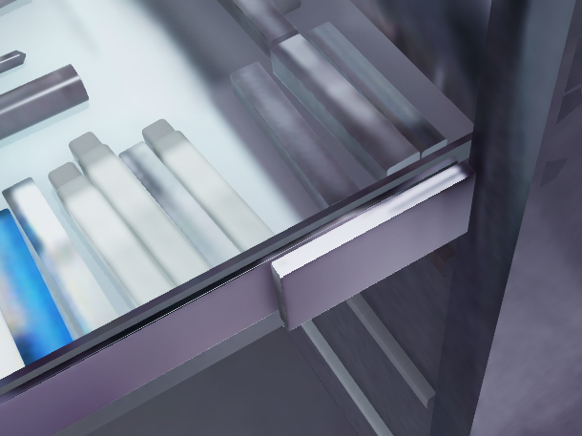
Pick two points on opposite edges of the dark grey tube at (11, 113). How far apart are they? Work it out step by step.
Real span ≈ 1.9 cm
Opposite edges: (2, 93), (19, 131)
Apparent span = sqrt((19 - 2)^2 + (131 - 93)^2) = 42 px
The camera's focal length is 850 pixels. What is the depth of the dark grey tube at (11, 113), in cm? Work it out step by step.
Distance = focal length * real span / apparent span = 850 * 1.9 / 42 = 38.5 cm
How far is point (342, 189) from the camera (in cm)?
36.6
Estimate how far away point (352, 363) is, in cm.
66.0
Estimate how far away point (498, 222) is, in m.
0.328
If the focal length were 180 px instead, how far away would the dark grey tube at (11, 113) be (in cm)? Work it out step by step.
Distance = focal length * real span / apparent span = 180 * 1.9 / 42 = 8.1 cm
